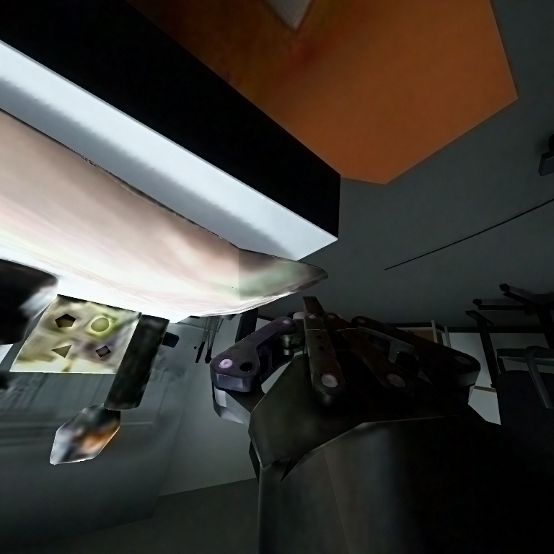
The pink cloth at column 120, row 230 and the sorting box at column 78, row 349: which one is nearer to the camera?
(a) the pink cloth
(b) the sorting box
a
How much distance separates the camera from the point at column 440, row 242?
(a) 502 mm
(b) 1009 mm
b
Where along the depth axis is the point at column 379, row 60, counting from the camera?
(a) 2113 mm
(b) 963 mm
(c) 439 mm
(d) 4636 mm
c
